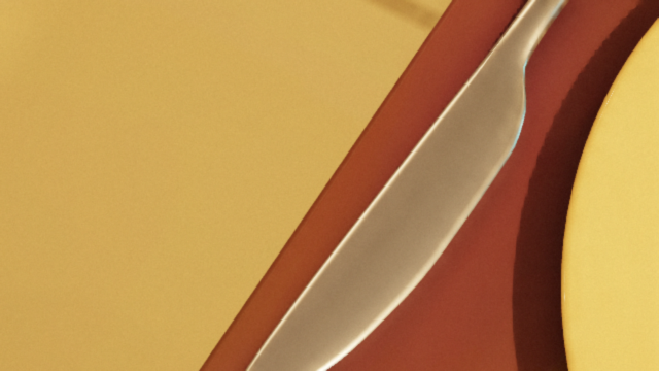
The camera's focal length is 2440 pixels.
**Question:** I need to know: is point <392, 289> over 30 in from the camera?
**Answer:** nope

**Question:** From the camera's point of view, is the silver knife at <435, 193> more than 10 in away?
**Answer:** yep

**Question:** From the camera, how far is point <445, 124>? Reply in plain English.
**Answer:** 22 in, roughly.

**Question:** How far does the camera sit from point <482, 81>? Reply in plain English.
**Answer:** Point <482, 81> sits about 22 in away.

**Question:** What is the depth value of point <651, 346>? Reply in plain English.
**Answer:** Maybe 20 in.

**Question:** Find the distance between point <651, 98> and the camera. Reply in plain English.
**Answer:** The depth is 21 in.

